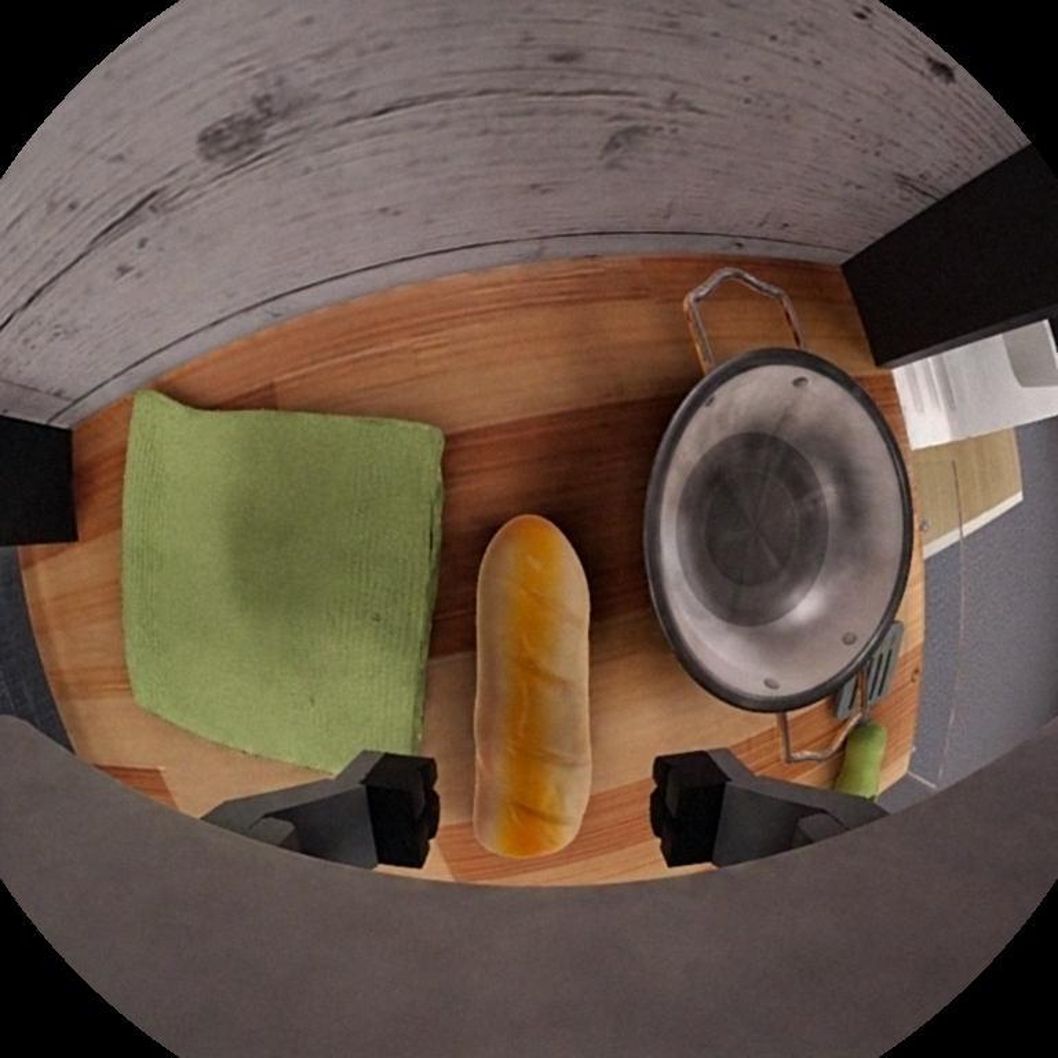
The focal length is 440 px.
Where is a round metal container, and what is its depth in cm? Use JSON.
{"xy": [729, 507], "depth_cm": 12.5}
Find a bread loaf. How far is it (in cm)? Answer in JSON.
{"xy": [546, 718], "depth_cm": 9.4}
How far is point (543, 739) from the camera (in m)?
0.094
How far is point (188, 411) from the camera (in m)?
0.101
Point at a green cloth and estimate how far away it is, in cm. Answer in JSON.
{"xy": [265, 591], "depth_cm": 10.7}
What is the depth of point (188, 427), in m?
0.101
